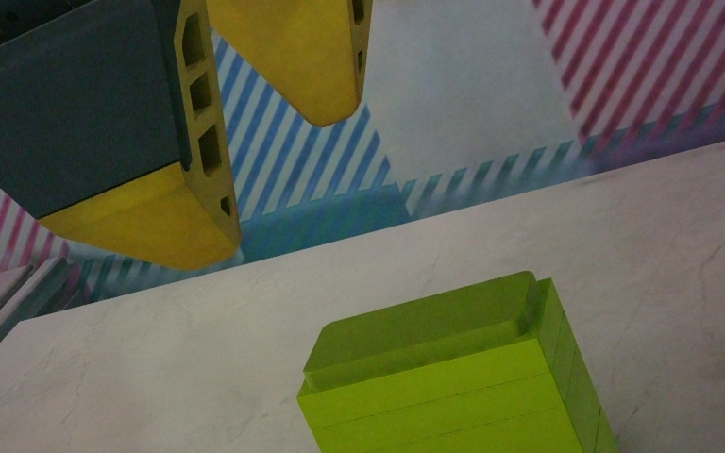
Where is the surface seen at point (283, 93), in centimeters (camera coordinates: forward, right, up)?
(43.3, -2.1, 3.6)

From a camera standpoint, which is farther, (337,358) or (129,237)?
(337,358)

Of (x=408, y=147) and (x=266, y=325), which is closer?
(x=266, y=325)

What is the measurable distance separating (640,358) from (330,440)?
116 millimetres

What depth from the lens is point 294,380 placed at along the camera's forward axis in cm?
55.6

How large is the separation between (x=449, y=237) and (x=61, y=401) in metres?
0.162

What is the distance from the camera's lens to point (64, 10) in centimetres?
31.3

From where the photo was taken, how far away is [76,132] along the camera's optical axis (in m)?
0.315

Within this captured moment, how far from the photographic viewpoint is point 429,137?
0.712 metres

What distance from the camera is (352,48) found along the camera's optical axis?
0.423 m

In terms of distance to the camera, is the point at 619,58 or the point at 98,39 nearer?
the point at 98,39

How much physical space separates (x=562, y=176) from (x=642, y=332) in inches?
8.69

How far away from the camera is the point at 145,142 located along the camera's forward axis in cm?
31.3

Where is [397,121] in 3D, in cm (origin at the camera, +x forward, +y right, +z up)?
(71.2, 1.6, 4.6)

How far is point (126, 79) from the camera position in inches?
12.11

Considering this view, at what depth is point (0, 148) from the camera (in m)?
0.321

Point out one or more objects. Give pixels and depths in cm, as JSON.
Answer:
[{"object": "green toy brick", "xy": [435, 343], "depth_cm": 38.8}]

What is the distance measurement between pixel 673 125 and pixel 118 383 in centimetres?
25.4
